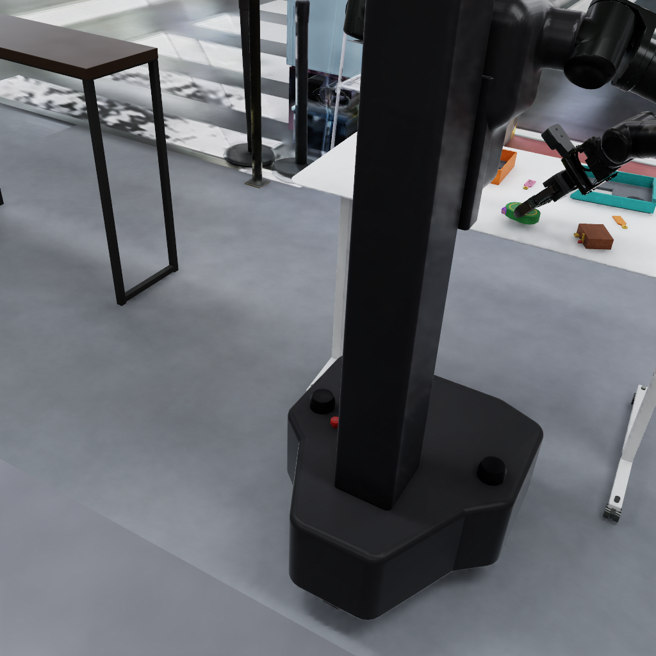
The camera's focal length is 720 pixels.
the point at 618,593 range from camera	1.86 meters.
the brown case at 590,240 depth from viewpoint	1.72 meters.
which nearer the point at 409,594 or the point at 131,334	The point at 409,594.
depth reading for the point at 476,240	3.43 meters.
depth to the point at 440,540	1.64 meters.
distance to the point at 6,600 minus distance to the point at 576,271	-1.47 meters.
